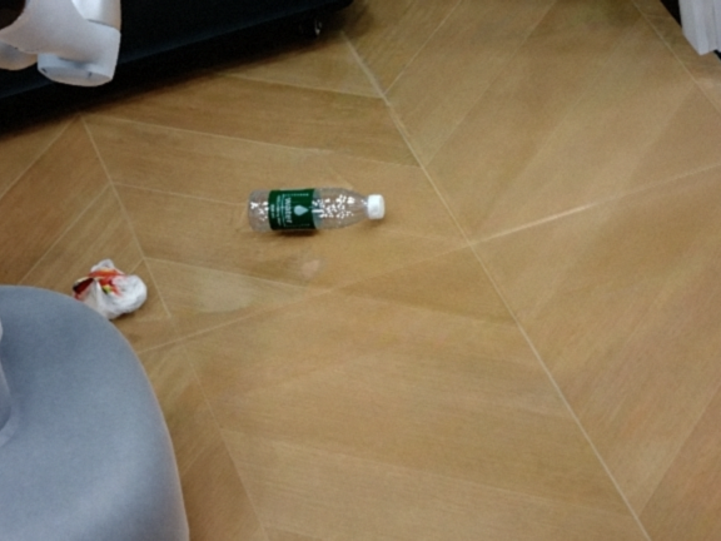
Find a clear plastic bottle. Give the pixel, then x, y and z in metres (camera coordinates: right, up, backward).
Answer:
[328, 200], at (-0.042, 0.092, -3.981)

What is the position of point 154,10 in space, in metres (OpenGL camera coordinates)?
(-0.301, 0.380, -4.377)

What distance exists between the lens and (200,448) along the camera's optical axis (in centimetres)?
369.3

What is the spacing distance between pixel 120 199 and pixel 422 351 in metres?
0.599

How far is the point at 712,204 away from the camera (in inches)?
154.13

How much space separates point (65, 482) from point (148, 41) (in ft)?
3.875

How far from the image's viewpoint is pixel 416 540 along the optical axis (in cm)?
349.0

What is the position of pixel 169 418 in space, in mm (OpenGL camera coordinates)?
(-239, -186, -3751)

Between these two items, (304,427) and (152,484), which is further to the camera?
(304,427)

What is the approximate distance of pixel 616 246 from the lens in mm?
3879

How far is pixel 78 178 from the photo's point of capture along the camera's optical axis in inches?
166.17

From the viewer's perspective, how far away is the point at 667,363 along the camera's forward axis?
12.040 feet

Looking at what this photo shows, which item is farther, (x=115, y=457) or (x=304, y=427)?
(x=304, y=427)

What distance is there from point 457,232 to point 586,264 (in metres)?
0.198

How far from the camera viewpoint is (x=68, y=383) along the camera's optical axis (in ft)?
11.173

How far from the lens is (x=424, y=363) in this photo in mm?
3752

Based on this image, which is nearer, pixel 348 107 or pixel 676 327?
pixel 676 327

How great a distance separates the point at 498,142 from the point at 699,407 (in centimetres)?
65.9
